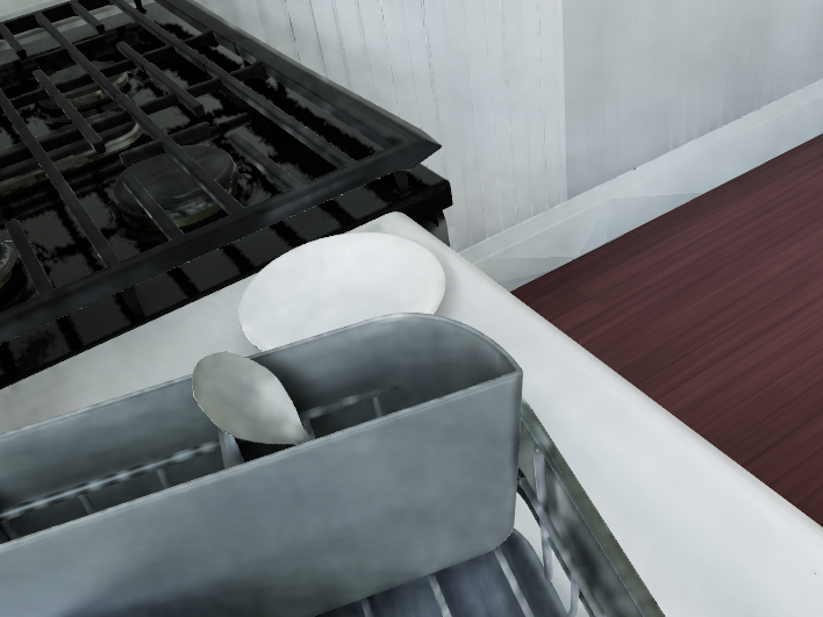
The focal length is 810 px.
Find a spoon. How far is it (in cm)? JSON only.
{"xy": [270, 417], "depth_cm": 30.1}
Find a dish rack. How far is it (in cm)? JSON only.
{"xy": [623, 612], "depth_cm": 27.5}
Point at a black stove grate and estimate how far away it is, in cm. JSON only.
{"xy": [317, 90], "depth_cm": 78.8}
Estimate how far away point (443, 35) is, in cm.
157.9
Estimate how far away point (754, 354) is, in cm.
174.5
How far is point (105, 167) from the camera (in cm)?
85.2
